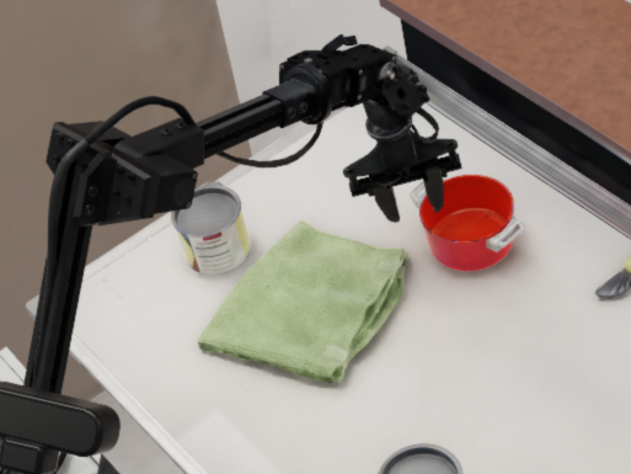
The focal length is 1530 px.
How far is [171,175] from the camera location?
105.0cm

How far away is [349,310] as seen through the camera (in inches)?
53.99

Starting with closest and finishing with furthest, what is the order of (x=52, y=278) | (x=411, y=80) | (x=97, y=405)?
(x=97, y=405) < (x=52, y=278) < (x=411, y=80)

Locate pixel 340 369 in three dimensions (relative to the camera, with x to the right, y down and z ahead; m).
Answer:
(0.022, 0.116, 1.339)

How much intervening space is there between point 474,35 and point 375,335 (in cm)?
32.6

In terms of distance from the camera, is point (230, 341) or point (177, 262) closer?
point (230, 341)

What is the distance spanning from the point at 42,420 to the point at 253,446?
45.1 centimetres

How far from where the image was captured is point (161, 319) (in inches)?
56.41

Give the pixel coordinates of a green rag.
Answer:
[330,297]

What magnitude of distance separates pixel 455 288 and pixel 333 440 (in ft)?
0.633

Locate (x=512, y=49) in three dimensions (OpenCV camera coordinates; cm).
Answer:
(19.0, -18.1, 146.6)

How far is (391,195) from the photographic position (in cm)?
134.0

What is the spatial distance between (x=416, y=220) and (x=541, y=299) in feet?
0.526

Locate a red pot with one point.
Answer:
(485, 201)

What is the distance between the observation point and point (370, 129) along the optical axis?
1291 mm

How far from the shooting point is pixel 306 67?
1.189 meters

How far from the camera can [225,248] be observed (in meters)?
1.439

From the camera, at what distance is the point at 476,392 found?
1.310m

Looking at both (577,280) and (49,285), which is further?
(577,280)
